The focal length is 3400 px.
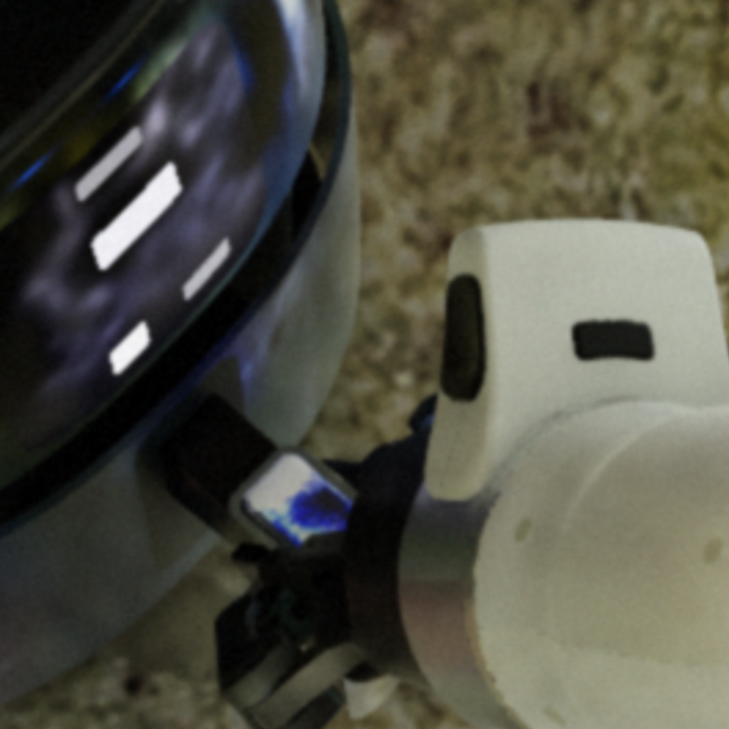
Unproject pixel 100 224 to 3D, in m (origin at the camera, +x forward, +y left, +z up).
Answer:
(0.902, 0.070, 0.037)

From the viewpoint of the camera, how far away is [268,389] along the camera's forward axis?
105.5cm

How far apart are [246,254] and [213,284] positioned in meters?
0.018

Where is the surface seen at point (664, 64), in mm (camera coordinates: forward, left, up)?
(1218, -107, 107)

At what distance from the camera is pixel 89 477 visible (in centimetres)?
98.0

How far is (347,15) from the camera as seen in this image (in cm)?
122.4

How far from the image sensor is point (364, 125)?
1.208 m

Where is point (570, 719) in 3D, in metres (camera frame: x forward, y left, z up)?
(0.779, -0.047, -0.081)

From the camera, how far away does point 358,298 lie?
118.4 centimetres

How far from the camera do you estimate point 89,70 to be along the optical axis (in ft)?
2.836

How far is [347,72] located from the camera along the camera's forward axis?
102.8 cm

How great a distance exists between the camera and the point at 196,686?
3.715 feet

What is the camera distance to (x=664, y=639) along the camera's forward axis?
70.8 cm
